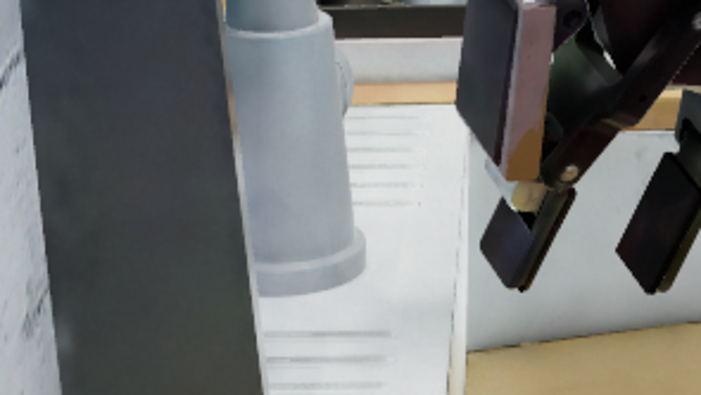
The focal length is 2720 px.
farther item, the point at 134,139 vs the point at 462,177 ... point at 462,177
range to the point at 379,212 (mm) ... 844
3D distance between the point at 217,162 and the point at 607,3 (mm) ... 152
